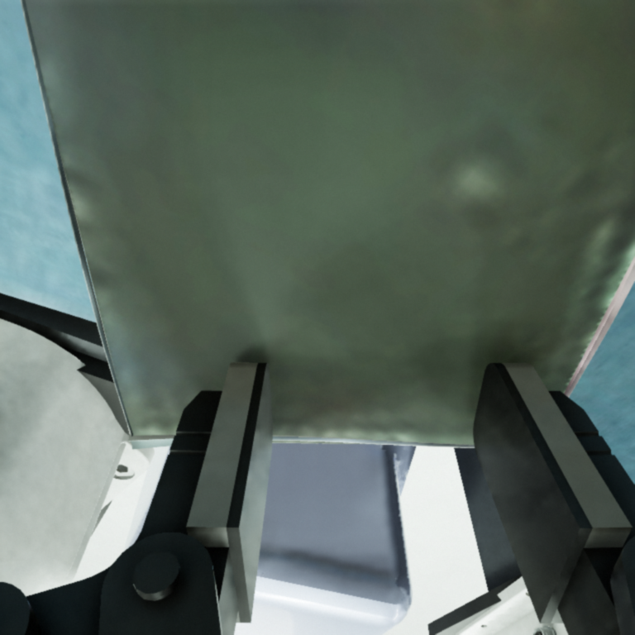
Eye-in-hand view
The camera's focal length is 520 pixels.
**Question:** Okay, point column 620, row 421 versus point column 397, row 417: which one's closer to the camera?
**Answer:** point column 397, row 417

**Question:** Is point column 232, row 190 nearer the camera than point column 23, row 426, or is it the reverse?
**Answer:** point column 232, row 190

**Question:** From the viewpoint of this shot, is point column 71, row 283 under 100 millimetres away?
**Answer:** no

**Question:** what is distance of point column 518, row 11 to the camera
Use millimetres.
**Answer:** 63 millimetres

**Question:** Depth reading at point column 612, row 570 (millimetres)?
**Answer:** 64 millimetres

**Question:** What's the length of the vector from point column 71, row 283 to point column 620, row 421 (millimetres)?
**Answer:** 305 millimetres

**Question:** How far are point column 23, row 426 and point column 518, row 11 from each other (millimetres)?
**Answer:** 245 millimetres

